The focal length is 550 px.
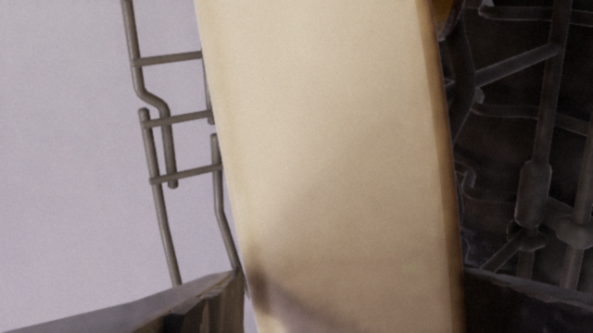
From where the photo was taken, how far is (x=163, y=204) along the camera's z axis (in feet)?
0.917

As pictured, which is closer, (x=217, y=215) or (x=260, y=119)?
(x=260, y=119)

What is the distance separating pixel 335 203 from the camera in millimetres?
71

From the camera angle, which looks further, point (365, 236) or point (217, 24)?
point (217, 24)

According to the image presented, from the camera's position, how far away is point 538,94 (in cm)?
17.1

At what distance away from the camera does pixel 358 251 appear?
0.070m

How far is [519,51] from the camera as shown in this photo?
0.571ft

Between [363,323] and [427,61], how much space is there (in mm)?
35

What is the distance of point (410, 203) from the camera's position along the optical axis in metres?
0.062

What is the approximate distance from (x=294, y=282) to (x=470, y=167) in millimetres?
129

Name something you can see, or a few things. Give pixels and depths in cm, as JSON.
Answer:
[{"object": "metal wire dish rack", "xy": [565, 223], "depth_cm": 15.7}]

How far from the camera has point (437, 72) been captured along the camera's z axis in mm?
59

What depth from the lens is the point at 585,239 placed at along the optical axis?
153 mm

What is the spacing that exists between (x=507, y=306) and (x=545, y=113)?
0.105m

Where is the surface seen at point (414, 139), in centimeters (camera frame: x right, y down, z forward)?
(1.3, -0.3, 6.0)

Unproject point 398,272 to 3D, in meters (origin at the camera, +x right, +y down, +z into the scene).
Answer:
(0.012, 0.013, 0.065)

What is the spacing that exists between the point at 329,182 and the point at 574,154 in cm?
12.1
